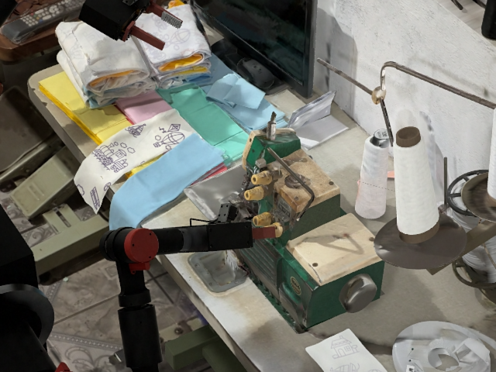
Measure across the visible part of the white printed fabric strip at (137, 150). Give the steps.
Actual span ~ 25.8 cm
Endpoints: (79, 191), (183, 118)
Apparent span = sqrt((183 - 79)**2 + (191 - 118)**2) = 127 px
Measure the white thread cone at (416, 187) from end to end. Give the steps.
Actual span ~ 18.4 cm
Endpoints: (413, 126), (419, 242)
Apparent span = sqrt((419 - 413)**2 + (242 - 126)**2) = 116 px
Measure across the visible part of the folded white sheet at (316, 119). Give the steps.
Actual span ~ 8.5 cm
Endpoints: (308, 103), (327, 140)
Apparent span = sqrt((327 - 308)**2 + (140 - 103)**2) = 42 px
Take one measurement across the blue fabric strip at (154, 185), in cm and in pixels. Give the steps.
Actual span ~ 25.5 cm
Endpoints: (109, 219), (211, 145)
Apparent span = sqrt((211 - 109)**2 + (219 - 145)**2) = 126 px
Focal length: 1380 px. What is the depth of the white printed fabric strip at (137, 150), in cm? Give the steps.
Distance = focal length * actual span / apparent span = 1380 * 25.8 / 127 = 280.3 cm
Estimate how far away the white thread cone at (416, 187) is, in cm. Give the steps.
Distance = focal length * actual span / apparent span = 1380 * 18.4 / 116 = 218.9 cm
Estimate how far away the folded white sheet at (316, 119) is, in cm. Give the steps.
Distance = focal length * actual span / apparent span = 1380 * 8.5 / 42 = 279.3 cm
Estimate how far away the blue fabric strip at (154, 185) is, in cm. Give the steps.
Distance = focal length * actual span / apparent span = 1380 * 25.5 / 126 = 279.3 cm
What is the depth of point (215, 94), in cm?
288.0
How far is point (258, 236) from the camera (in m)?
2.34
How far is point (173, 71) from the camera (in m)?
2.89
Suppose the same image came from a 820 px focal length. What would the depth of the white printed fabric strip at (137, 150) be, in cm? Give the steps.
Distance = focal length * actual span / apparent span = 820 * 25.8 / 127 = 166.6 cm
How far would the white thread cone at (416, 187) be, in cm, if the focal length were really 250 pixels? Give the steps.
Distance = focal length * actual span / apparent span = 250 * 18.4 / 116 = 39.7 cm
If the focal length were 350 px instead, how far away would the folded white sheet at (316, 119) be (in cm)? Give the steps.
Distance = focal length * actual span / apparent span = 350 * 8.5 / 42 = 70.8 cm
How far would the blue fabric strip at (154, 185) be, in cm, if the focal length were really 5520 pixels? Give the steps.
Distance = focal length * actual span / apparent span = 5520 * 25.5 / 126 = 1117.1 cm
